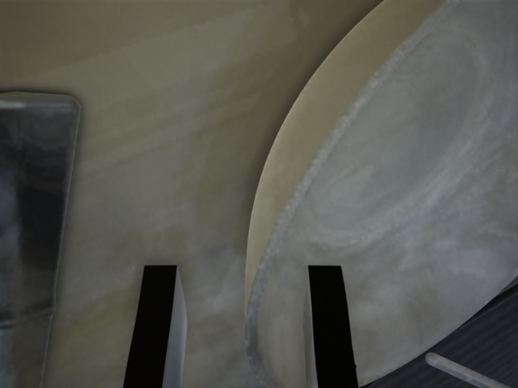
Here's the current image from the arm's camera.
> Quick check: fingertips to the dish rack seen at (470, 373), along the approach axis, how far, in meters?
0.019 m along the approach axis.
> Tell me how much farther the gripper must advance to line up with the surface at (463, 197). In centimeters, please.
The surface at (463, 197): 6.3 cm.
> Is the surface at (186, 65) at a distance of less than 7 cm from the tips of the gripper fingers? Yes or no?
Yes.
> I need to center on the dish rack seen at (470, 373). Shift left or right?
My answer: right.
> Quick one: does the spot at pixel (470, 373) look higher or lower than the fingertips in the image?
The spot at pixel (470, 373) is lower in the image.
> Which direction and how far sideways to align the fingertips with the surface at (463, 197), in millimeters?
About 71 mm to the right.
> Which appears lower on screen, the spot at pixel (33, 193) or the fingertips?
The fingertips are lower in the photo.
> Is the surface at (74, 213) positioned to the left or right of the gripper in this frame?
Going by the photo, left.
